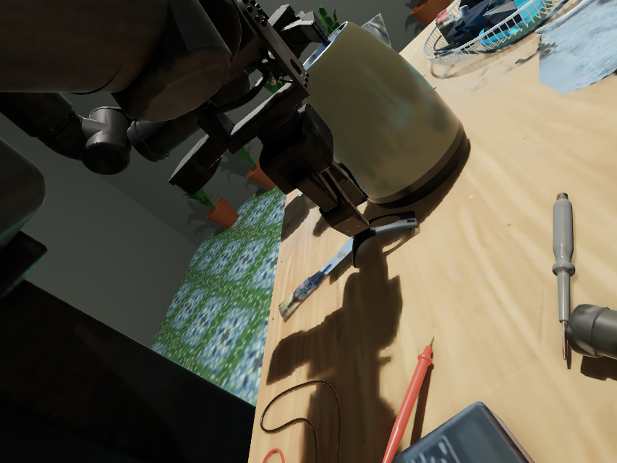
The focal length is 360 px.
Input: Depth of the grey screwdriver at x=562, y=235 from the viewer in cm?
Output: About 25.5 centimeters
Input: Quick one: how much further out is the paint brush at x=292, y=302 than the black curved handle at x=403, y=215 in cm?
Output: About 7.2 centimeters
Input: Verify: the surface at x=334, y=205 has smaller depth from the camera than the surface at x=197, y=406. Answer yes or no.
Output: Yes
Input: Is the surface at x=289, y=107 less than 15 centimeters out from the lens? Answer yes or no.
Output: No
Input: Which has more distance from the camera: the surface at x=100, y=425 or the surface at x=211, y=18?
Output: The surface at x=100, y=425
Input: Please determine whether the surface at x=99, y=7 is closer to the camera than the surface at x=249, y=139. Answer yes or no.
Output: Yes
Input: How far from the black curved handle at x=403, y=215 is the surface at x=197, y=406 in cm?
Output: About 43.6 centimeters
